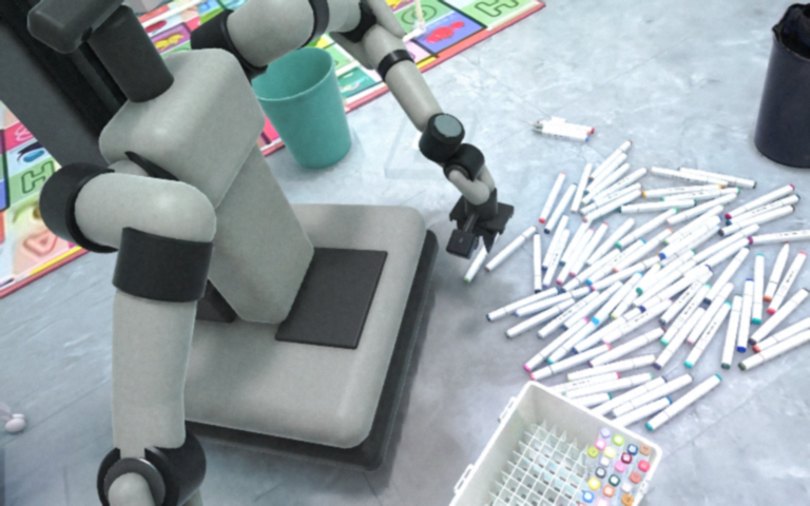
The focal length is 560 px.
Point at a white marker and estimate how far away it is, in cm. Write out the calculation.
Position in the image: (559, 365)
Edge pixels: (550, 370), (610, 346)
Apparent size = sqrt((610 - 550)^2 + (370 - 346)^2) = 65 px
True size ≈ 11.5 cm
Distance from the camera = focal length * true size / apparent size = 560 * 11.5 / 65 = 99.1 cm
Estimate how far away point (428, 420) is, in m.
1.001
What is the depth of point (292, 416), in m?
0.846
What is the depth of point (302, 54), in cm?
145.4
